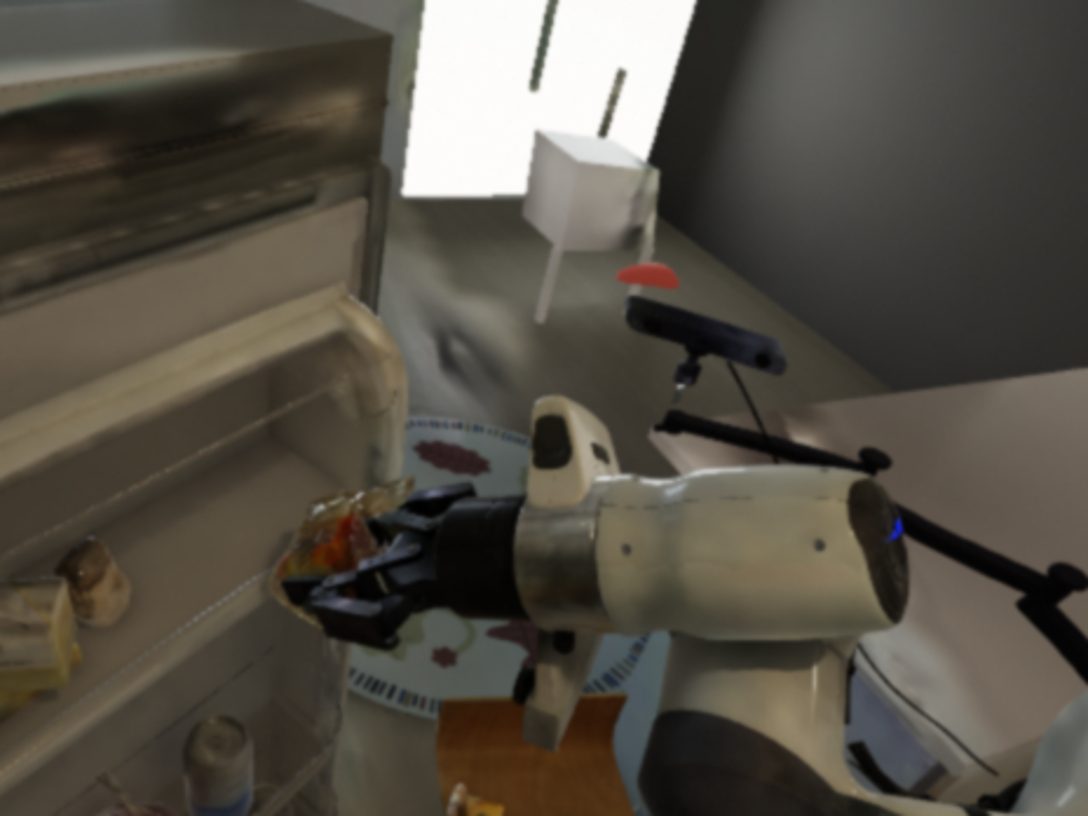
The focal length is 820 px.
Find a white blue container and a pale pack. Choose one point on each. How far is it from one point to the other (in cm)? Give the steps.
White blue container: at (216, 793), depth ≈ 78.6 cm
Pale pack: at (10, 638), depth ≈ 43.8 cm
Gap across the image ≈ 20.0 cm
Depth gap = 78.6 - 43.8 = 34.8 cm
Distance = √(gap across the image² + depth gap²) = √(20.0² + 34.8²) = 40.1 cm
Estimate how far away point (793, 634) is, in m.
0.385
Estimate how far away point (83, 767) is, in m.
0.727
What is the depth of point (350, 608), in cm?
47.3
